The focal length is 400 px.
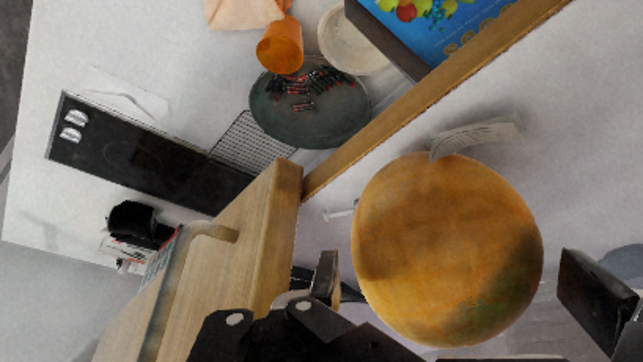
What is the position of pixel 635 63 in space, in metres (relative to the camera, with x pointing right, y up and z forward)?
(0.116, 0.043, 0.139)

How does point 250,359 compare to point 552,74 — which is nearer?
point 250,359

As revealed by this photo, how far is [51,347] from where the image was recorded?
1565 millimetres

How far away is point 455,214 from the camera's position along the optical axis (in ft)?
0.463

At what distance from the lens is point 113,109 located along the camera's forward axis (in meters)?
0.948

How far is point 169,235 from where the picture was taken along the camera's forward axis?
1.366 metres

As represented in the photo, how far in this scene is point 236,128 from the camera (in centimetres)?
96.4

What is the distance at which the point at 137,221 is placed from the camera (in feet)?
4.112

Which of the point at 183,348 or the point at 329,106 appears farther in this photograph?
the point at 329,106

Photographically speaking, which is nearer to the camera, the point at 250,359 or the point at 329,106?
the point at 250,359

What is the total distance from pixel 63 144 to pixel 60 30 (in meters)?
0.365

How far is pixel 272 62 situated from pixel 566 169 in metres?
0.605

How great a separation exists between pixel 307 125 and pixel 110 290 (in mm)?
1315

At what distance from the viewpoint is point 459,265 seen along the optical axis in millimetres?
136

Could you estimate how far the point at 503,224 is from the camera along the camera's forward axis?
0.139m

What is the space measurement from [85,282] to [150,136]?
103.7 cm

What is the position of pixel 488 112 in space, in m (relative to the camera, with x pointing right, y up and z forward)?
(0.071, 0.029, 0.165)
